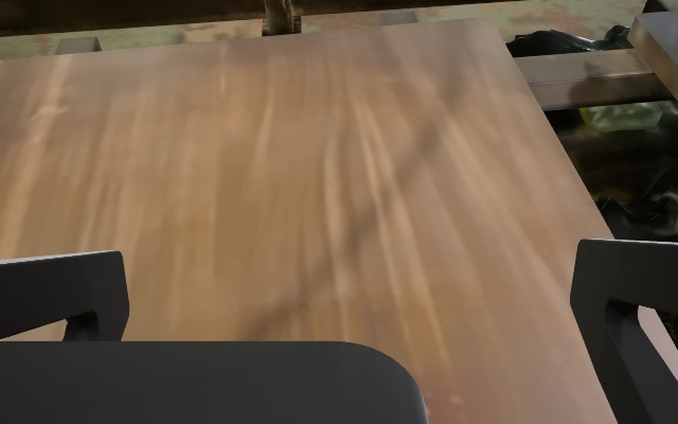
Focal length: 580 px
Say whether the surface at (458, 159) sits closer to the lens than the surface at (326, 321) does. no
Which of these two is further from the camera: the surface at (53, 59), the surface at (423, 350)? the surface at (53, 59)
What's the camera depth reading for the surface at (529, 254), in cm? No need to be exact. 30 centimetres
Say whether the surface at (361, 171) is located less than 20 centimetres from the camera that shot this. no
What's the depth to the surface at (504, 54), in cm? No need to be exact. 42 centimetres
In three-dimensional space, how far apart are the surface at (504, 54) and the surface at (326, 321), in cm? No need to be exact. 25 centimetres
